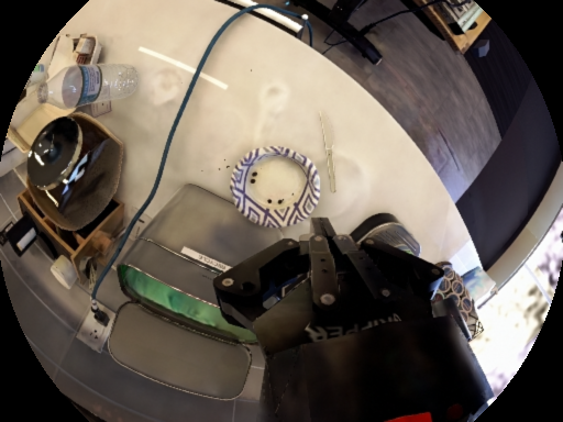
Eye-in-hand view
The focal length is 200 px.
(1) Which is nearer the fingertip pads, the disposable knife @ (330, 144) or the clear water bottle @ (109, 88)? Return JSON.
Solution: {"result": "disposable knife"}
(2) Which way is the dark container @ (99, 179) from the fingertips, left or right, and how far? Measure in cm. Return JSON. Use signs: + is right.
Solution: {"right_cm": -37.5}
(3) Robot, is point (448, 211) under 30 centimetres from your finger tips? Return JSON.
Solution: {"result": false}
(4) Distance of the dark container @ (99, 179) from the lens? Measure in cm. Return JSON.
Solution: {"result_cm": 25.4}
